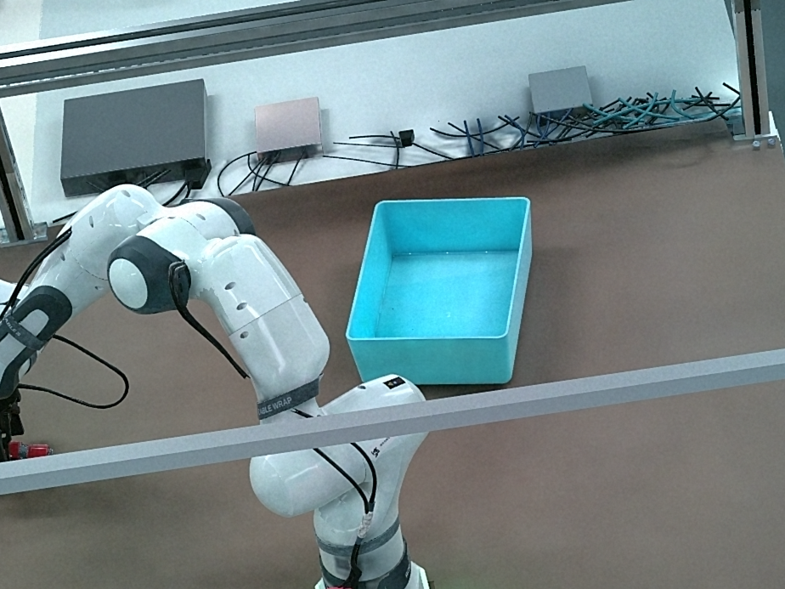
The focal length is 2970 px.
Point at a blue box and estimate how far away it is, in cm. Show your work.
Location: (456, 263)
Opposite edges: (355, 290), (525, 290)
Size in the image = 525 - 355 = 170 px
Physical size: about 25.4 cm
Depth = focal length * physical size / size in the image = 2970 * 25.4 / 170 = 443.8 cm
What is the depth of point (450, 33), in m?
5.07
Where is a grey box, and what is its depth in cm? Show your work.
Location: (558, 93)
Opposite edges: (531, 99), (590, 90)
Size in the image = sqrt((590 - 531)^2 + (99 - 90)^2) = 60 px
Physical size: about 9.7 cm
Depth = focal length * physical size / size in the image = 2970 * 9.7 / 60 = 480.1 cm
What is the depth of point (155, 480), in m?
4.32
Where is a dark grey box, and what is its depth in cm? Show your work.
Location: (96, 145)
Opposite edges: (62, 149), (208, 126)
Size in the image = sqrt((208 - 62)^2 + (149 - 126)^2) = 148 px
Physical size: about 24.5 cm
Depth = focal length * physical size / size in the image = 2970 * 24.5 / 148 = 491.7 cm
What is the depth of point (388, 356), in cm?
435.5
